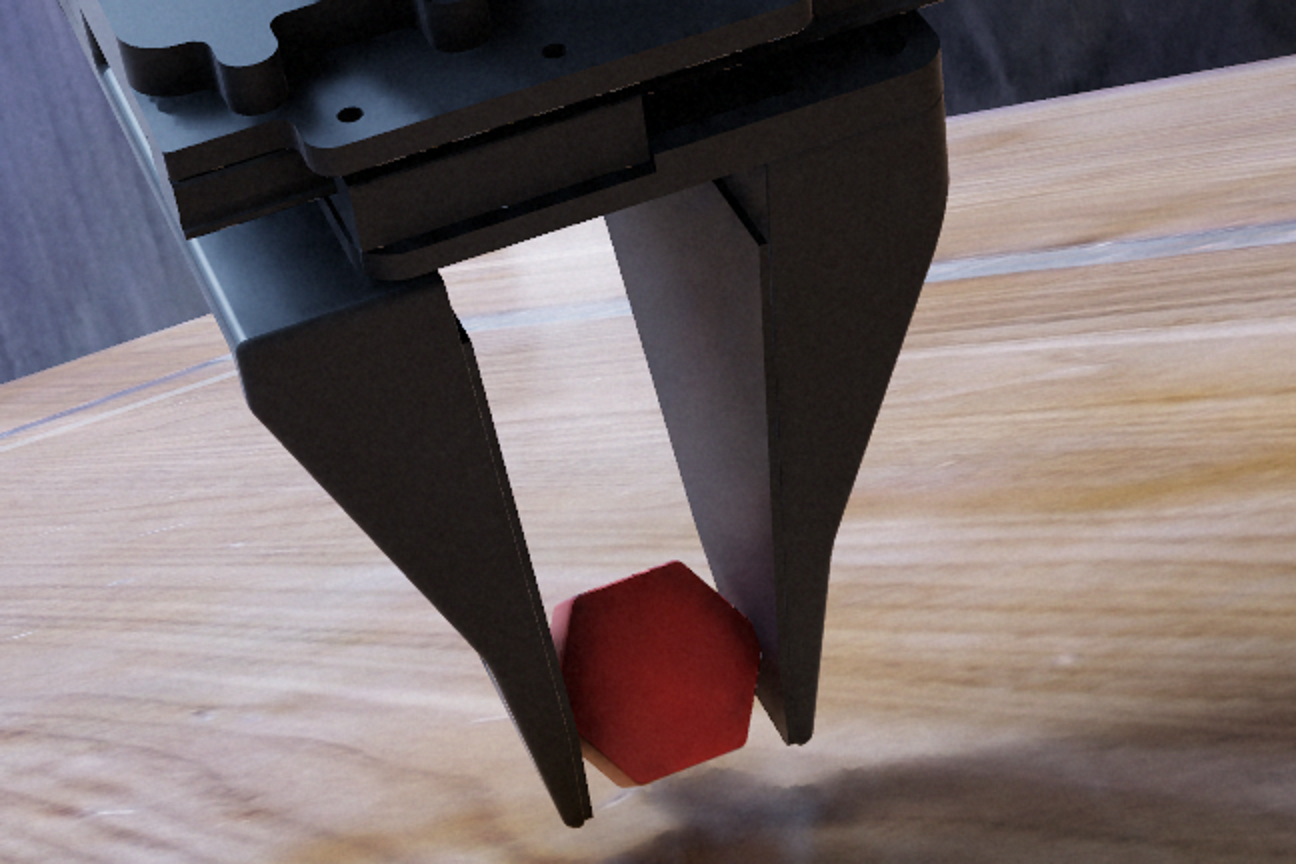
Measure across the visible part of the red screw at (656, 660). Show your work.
Physical size ≈ 2.2 cm
Opposite edges: (626, 576), (695, 765)
Apparent size = √((695 - 626)² + (765 - 576)²) = 201 px
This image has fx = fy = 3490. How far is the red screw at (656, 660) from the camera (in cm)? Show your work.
Distance from the camera = focal length × physical size / apparent size = 3490 × 2.2 / 201 = 38.2 cm
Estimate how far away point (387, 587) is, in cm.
60.8
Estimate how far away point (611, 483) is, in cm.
65.0
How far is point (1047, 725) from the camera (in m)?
0.384
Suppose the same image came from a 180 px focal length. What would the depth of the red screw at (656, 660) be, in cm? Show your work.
Distance from the camera = focal length × physical size / apparent size = 180 × 2.2 / 201 = 2.0 cm
